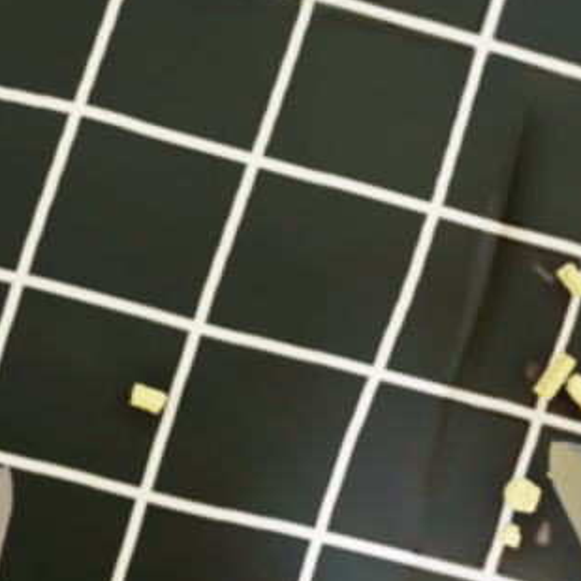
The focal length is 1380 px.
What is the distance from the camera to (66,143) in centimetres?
32.2

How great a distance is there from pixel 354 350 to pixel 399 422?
0.82 inches

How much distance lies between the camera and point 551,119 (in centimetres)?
34.1

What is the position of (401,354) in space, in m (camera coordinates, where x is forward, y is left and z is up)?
(0.338, -0.027, -0.015)

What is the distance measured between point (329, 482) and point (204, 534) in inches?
1.30

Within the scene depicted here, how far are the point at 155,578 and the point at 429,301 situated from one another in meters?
0.094

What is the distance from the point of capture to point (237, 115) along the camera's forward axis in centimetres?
32.8

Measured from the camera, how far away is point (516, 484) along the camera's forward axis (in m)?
0.339

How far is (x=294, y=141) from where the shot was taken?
331 millimetres

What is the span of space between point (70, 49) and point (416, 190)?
0.295ft

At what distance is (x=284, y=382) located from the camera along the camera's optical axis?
33.4 centimetres

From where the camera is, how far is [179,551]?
0.332 meters

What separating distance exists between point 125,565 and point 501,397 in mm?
100

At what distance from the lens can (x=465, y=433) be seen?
341 millimetres

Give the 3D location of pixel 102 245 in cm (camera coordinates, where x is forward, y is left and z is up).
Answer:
(32.5, 4.5, 1.1)

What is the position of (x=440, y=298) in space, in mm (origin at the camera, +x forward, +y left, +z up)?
(339, -37, -2)

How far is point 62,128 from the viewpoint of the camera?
32.2 cm
